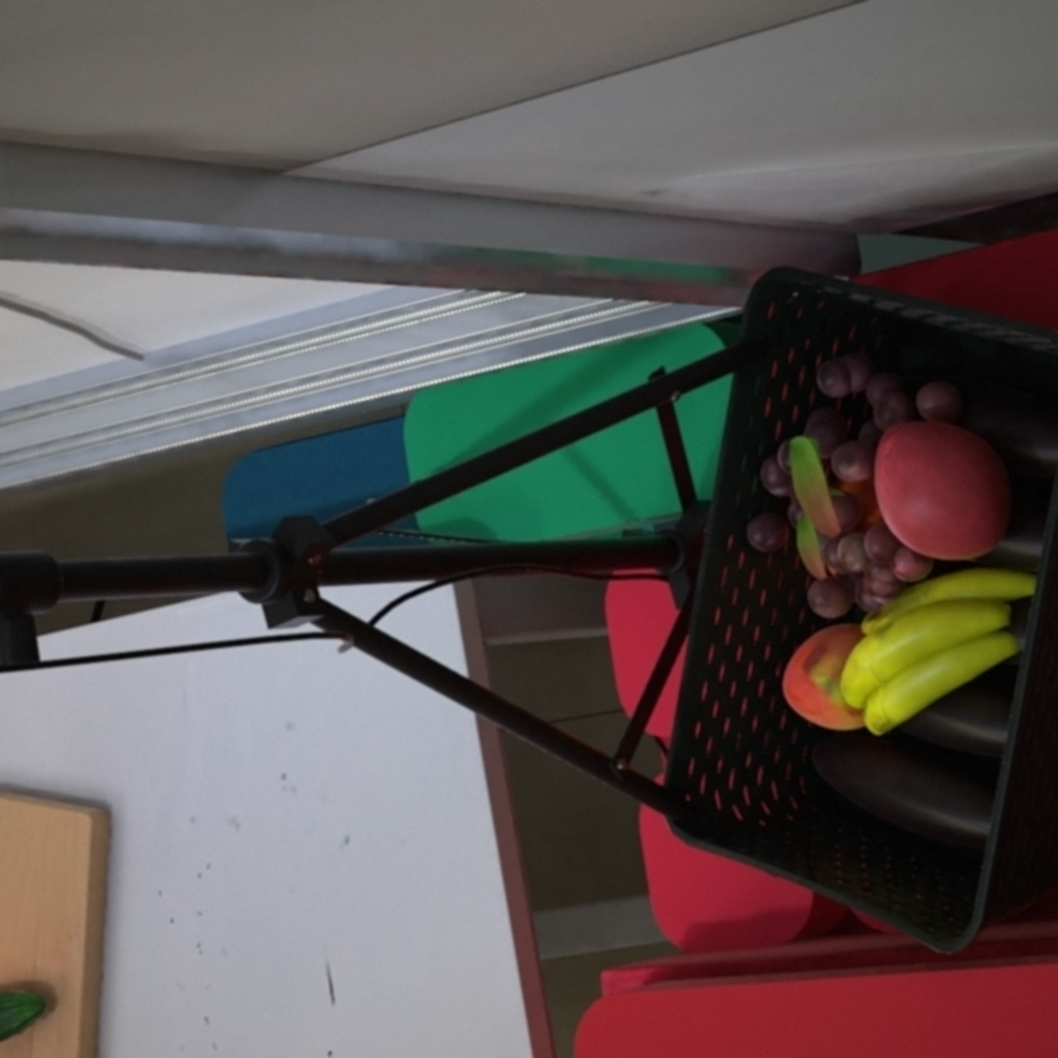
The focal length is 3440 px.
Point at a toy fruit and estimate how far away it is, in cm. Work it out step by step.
Pixel: (892, 661)
Edges: (883, 372), (918, 711)
Apparent size = √((918 - 883)² + (711 - 372)²) = 341 px
Actual size ≈ 21.7 cm
Depth = focal length × actual size / apparent size = 3440 × 21.7 / 341 = 218.9 cm
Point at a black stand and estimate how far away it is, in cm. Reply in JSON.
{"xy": [249, 566], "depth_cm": 196.3}
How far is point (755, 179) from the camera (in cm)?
203.9
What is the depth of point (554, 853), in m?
3.039
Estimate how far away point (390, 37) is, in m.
1.538
